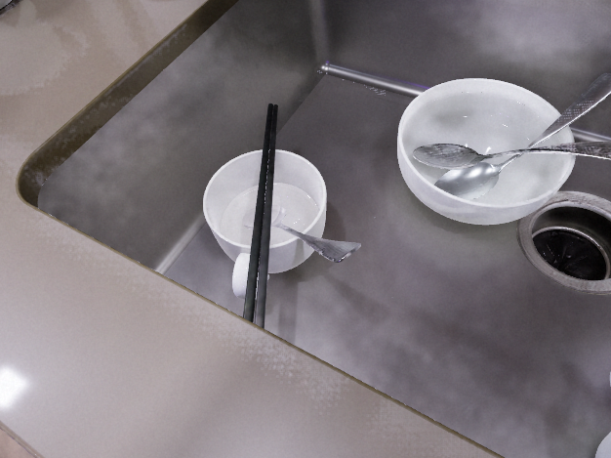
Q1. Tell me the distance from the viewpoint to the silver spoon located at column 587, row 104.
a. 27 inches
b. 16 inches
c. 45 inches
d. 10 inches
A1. b

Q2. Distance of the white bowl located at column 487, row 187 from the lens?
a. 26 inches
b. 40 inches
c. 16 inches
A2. c

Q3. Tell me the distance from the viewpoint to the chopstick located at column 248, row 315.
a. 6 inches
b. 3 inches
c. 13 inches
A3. c

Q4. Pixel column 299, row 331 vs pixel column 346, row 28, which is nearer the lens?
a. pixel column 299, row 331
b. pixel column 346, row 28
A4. a

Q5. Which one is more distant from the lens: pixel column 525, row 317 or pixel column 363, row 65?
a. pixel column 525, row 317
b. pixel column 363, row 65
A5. b

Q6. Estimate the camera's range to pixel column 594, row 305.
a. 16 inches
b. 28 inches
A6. a

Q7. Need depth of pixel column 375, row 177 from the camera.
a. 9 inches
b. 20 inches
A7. b

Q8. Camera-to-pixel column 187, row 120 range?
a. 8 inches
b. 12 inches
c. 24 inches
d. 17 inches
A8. d

